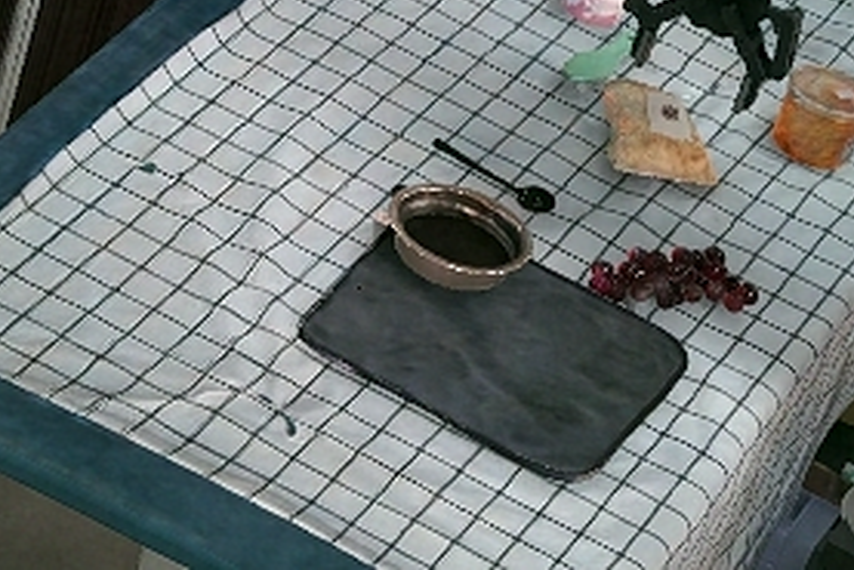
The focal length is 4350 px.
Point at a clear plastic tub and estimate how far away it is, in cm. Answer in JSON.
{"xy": [840, 143], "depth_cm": 419.3}
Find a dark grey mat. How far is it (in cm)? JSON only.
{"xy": [504, 349], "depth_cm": 378.7}
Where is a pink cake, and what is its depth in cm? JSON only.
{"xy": [587, 4], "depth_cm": 430.7}
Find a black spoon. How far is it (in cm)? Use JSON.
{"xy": [541, 204], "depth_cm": 400.6}
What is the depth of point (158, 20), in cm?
410.6
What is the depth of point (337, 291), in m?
3.793
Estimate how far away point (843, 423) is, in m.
4.653
